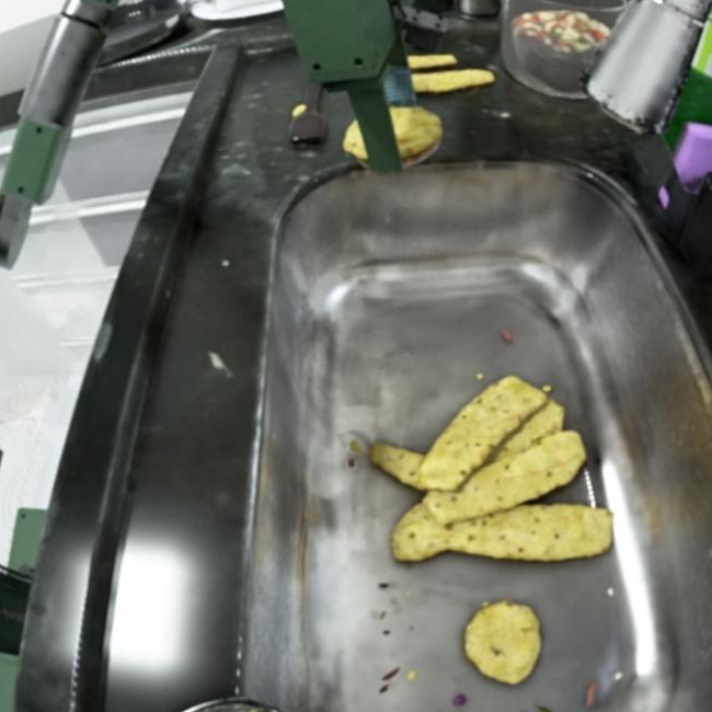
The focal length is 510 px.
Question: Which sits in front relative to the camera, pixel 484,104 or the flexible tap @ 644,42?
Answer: flexible tap @ 644,42

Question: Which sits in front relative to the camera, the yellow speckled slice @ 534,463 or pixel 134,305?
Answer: pixel 134,305

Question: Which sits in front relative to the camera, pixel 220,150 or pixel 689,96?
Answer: pixel 689,96

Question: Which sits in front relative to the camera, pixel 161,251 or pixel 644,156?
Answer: pixel 161,251

